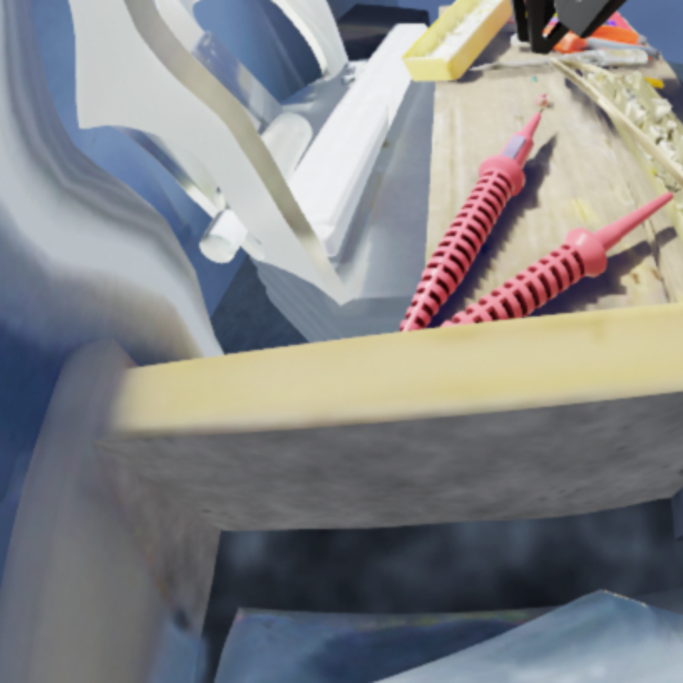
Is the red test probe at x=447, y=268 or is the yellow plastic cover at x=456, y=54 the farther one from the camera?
yellow plastic cover
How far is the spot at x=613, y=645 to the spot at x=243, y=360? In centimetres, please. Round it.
10
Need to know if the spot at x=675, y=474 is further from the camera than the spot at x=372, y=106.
no
